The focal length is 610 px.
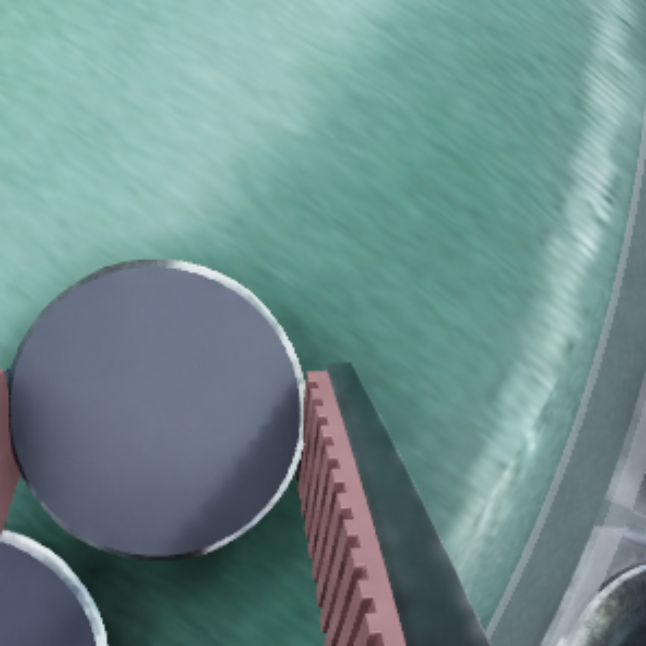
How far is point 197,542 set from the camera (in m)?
0.09

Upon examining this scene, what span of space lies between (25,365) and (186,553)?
0.04m

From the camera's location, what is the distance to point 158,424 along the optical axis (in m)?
0.09

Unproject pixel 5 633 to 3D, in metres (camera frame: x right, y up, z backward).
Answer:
(-0.053, -0.056, -0.087)

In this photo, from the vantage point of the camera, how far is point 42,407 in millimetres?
82

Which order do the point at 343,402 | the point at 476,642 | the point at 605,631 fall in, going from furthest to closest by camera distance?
the point at 605,631
the point at 343,402
the point at 476,642

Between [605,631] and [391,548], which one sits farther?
[605,631]

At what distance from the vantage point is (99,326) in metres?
0.08

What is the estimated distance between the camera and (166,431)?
0.279 feet

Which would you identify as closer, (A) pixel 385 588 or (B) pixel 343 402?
(A) pixel 385 588

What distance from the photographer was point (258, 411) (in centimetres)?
8.8

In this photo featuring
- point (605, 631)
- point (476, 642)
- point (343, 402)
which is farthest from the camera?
point (605, 631)

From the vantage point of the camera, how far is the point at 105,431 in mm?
83

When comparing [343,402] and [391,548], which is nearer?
[391,548]

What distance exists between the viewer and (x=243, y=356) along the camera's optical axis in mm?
88

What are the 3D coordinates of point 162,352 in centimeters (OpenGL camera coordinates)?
(-2.3, -0.4, -8.5)

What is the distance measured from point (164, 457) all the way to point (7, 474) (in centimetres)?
2.4

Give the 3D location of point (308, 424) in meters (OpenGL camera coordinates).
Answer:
(-0.002, -0.014, -0.085)

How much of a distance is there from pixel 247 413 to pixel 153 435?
0.55 inches

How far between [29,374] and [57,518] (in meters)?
0.02

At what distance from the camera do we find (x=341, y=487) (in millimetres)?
68
